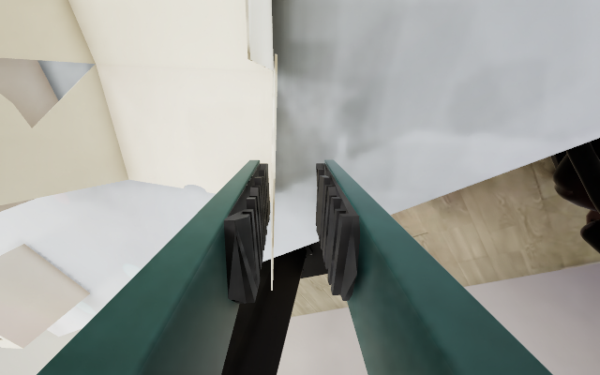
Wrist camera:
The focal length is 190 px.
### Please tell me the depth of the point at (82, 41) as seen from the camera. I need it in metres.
Approx. 0.116m.

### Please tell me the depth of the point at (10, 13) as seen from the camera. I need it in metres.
Approx. 0.093m.

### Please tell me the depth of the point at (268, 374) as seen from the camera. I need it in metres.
Approx. 0.423m.

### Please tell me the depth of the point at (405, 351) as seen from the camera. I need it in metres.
Approx. 0.023m.

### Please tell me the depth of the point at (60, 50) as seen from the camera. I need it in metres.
Approx. 0.109m.

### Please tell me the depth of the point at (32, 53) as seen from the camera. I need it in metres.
Approx. 0.101m.

